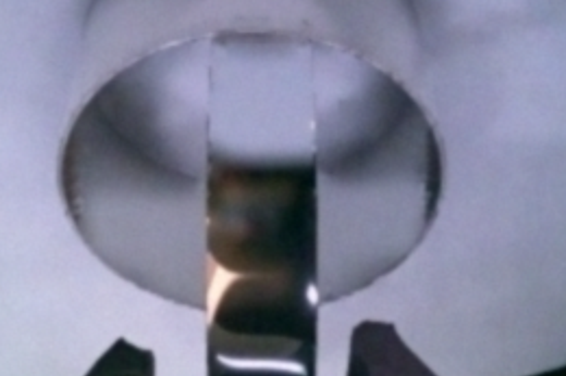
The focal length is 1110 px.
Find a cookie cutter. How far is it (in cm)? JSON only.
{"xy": [264, 298], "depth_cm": 14.5}
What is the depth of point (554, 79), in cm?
21.0
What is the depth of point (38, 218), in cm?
23.9
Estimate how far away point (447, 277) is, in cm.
25.0
